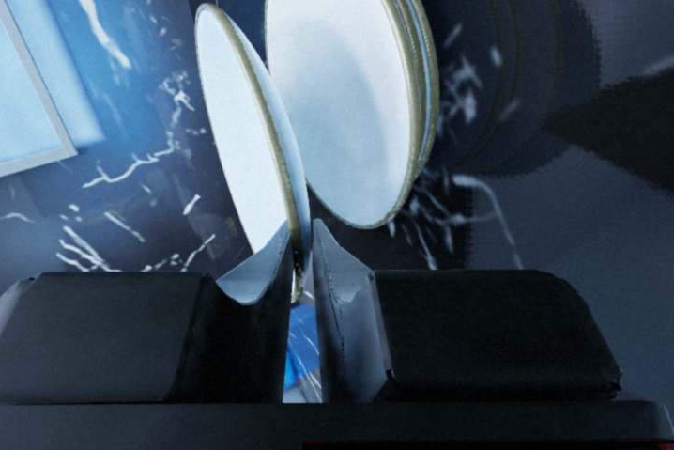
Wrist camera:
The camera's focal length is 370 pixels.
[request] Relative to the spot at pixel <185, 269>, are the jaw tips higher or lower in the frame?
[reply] higher
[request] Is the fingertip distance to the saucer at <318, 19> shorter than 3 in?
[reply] no
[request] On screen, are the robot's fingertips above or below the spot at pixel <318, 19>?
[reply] below
